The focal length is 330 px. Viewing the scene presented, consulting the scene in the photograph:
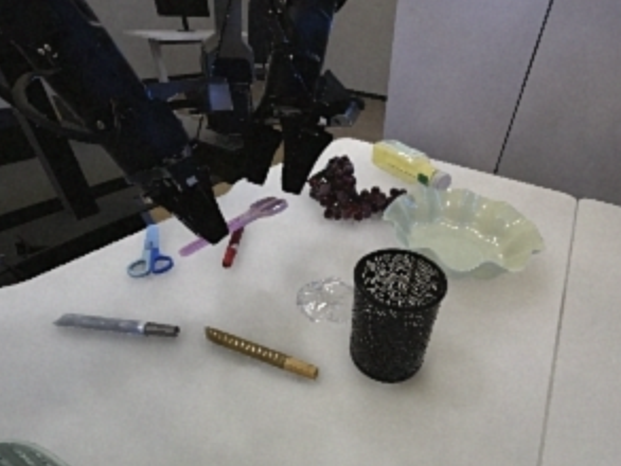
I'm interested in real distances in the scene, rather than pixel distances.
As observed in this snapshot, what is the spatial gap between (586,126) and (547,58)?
212mm

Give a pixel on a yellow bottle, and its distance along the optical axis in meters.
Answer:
[386,155], 0.715 meters

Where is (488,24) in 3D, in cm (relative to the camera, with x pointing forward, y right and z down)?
(88.3, 50.5, -56.4)

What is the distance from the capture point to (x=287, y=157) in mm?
344

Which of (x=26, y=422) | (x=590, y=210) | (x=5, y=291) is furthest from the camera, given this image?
(x=590, y=210)

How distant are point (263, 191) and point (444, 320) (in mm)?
423

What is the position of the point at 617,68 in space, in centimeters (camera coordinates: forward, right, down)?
(75.0, 78.2, -40.7)

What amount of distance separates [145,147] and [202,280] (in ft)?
0.664

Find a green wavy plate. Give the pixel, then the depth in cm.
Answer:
(488, 253), 46.5 cm

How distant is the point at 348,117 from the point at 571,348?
0.370 meters

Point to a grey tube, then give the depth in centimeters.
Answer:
(126, 327), 36.9 centimeters

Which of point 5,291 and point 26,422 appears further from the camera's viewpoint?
point 5,291

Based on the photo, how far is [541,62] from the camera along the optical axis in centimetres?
84.1

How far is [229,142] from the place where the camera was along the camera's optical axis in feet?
2.605

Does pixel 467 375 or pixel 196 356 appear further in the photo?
pixel 196 356

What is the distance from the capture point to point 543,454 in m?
0.237

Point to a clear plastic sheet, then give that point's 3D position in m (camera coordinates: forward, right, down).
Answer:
[331, 303], at (0.368, 0.032, 0.084)

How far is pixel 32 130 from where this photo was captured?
59.1 centimetres

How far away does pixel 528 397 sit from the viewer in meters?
0.279

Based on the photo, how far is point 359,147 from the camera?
885 mm

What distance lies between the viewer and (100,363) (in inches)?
13.67

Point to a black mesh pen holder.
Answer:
(386, 348)
